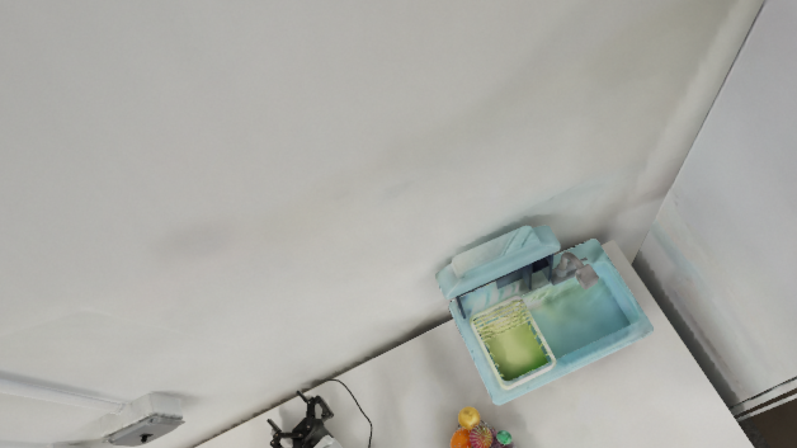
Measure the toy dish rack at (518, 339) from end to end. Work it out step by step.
Real size ≈ 18.5 cm
Opposite edges: (494, 305), (531, 379)
Apparent size = √((531 − 494)² + (379 − 305)²) = 83 px
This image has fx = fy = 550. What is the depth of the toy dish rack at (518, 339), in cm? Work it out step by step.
Depth = focal length × real size / apparent size = 550 × 18.5 / 83 = 122.6 cm
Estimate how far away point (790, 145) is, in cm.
86.3
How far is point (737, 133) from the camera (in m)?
0.96
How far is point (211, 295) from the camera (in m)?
0.84
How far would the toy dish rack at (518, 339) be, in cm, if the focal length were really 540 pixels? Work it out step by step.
Depth = focal length × real size / apparent size = 540 × 18.5 / 83 = 120.4 cm
